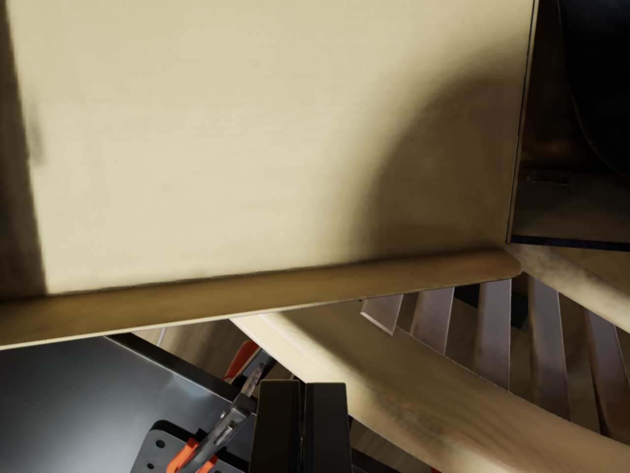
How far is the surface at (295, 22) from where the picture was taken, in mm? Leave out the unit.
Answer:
247
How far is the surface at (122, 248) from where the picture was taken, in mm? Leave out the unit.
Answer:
259
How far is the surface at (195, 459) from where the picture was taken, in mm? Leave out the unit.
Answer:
486
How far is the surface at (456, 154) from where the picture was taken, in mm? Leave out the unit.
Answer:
284
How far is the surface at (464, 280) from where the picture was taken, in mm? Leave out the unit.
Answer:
274
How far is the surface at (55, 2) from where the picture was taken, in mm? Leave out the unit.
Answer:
223
